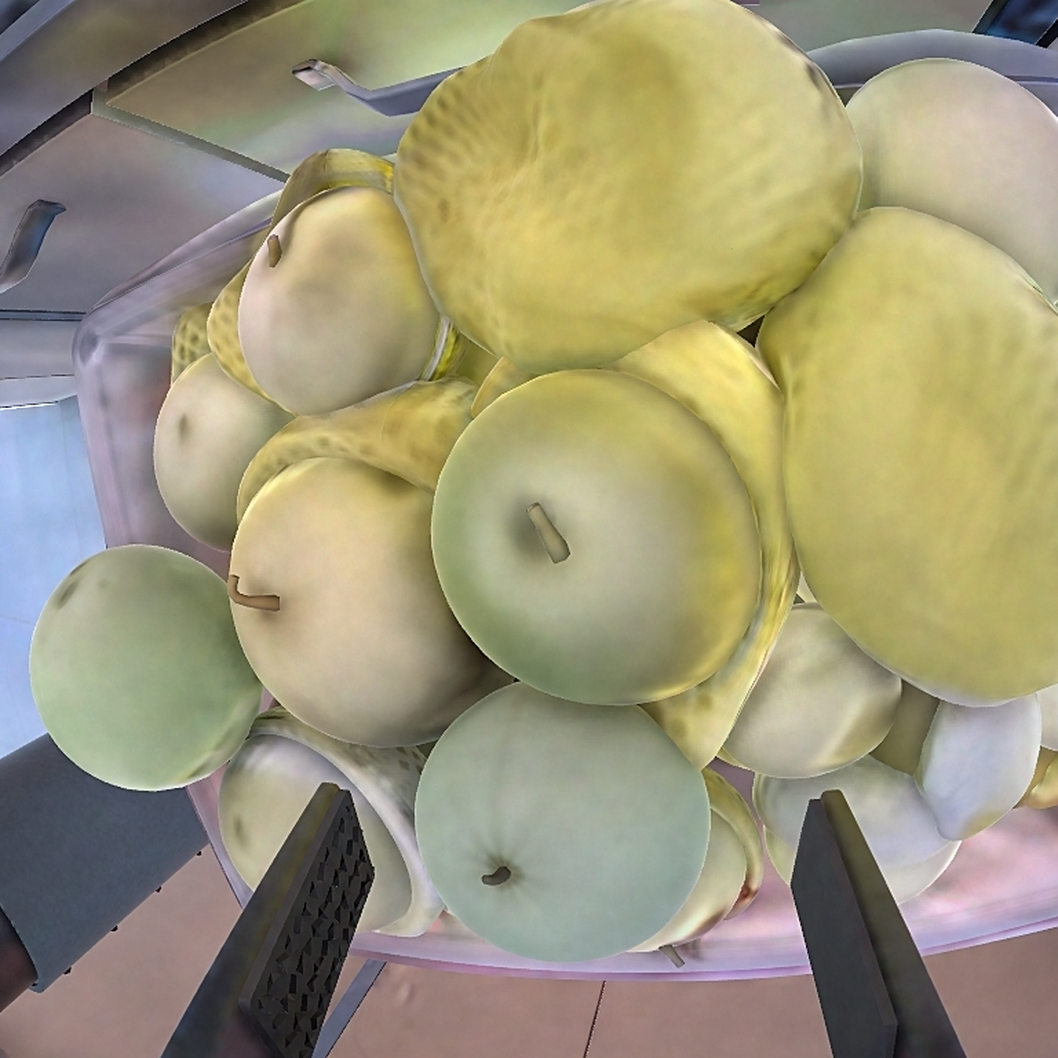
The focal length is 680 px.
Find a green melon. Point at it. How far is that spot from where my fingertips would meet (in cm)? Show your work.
Where the fingertips would meet: pixel (577, 848), depth ≈ 11.7 cm
Green melon: pixel (659, 588), depth ≈ 15.6 cm
Ahead = object depth − fingertip depth = 15.6 − 11.7 = 3.9 cm
Right of the fingertips ≈ 1.7 cm
Down from the fingertips ≈ -4.6 cm
Total distance = √(ahead² + right² + down²) = √(3.9² + 1.7² + (-4.6)²) = 6.3 cm
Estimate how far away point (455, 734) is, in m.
0.206
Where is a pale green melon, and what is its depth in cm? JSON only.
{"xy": [168, 700], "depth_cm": 19.2}
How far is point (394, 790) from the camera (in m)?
0.223
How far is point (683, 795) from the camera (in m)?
0.196
